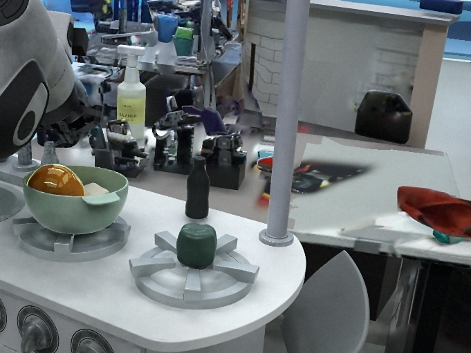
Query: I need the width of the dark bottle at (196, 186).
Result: 3.0 cm
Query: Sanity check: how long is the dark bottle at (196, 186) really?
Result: 8.3 cm
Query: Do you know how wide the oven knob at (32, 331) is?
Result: 2.8 cm
